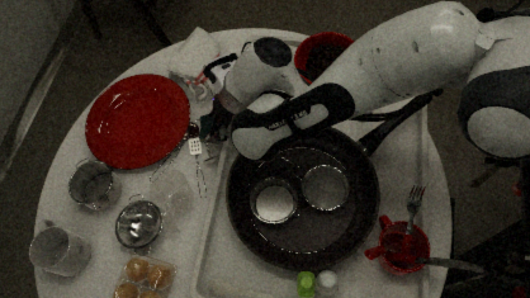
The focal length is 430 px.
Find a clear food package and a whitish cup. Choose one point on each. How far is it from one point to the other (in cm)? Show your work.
Clear food package: pixel (151, 289), depth ~ 79.2 cm
Whitish cup: pixel (57, 251), depth ~ 90.7 cm
Offset across the image ~ 23.2 cm
Depth offset = 90.7 - 79.2 = 11.5 cm
Straight-line distance = sqrt(offset across the image**2 + depth offset**2) = sqrt(23.2**2 + 11.5**2) = 25.9 cm
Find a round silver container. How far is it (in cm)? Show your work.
Location: (147, 214)
Edges: (119, 214), (157, 235)
Size in pixels = sqrt((157 - 119)**2 + (235 - 214)**2) = 43 px
Actual size ~ 9.2 cm
Depth = focal length * actual size / size in pixels = 430 * 9.2 / 43 = 92.0 cm
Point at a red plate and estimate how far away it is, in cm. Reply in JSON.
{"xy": [148, 121], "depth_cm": 104.5}
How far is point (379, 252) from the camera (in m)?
0.730
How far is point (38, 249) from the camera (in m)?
0.850
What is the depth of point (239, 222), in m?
0.871
